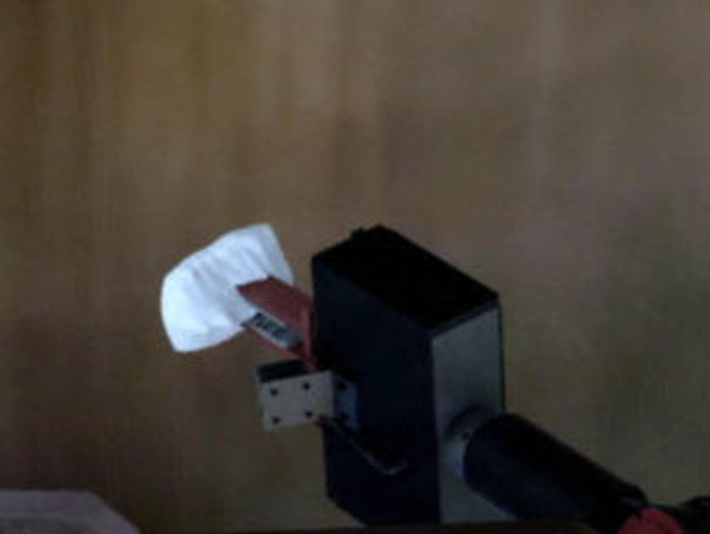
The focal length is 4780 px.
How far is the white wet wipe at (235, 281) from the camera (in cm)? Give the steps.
Real size ≈ 7.0 cm
Opposite edges: (164, 322), (282, 255)
Size in the image = √((282 − 164)² + (322 − 255)²) = 136 px
Depth = focal length × real size / size in the image = 4780 × 7.0 / 136 = 246.0 cm
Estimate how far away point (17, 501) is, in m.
2.506
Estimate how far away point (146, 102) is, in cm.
258.3
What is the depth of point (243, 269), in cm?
233.5
